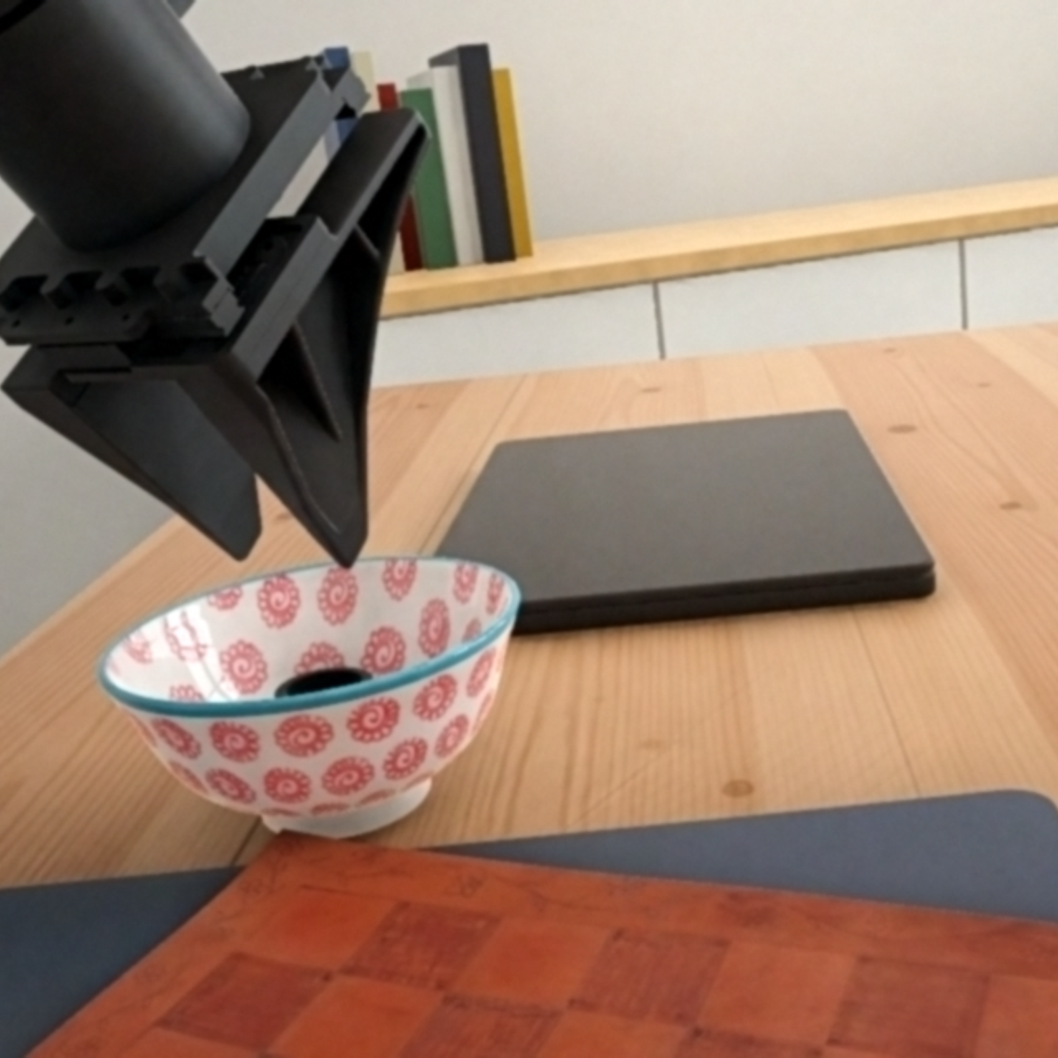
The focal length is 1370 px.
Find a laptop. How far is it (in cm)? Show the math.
Pixel: (627, 508)
Edges: (438, 545), (900, 501)
Apparent size = √((900 − 438)² + (545 − 501)²) = 464 px
Physical size ≈ 21.1 cm
Depth = focal length × physical size / apparent size = 1370 × 21.1 / 464 = 62.3 cm
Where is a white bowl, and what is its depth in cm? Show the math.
Pixel: (257, 759)
Edges: (143, 737), (502, 666)
Apparent size = √((502 − 143)² + (737 − 666)²) = 366 px
Physical size ≈ 9.6 cm
Depth = focal length × physical size / apparent size = 1370 × 9.6 / 366 = 35.9 cm
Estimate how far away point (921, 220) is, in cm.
164.9
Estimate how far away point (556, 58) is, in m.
1.892
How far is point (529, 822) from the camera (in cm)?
39.5
